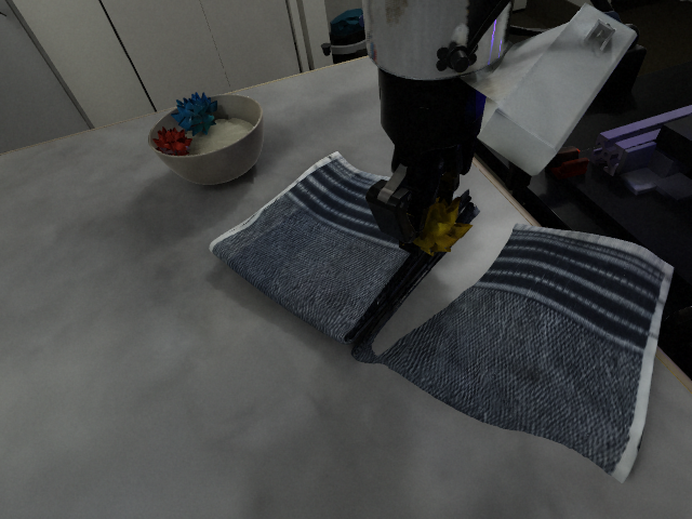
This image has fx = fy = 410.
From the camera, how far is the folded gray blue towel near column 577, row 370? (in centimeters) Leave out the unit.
32.3
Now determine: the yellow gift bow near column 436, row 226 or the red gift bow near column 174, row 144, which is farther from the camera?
red gift bow
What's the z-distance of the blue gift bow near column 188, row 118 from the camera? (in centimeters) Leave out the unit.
54.9
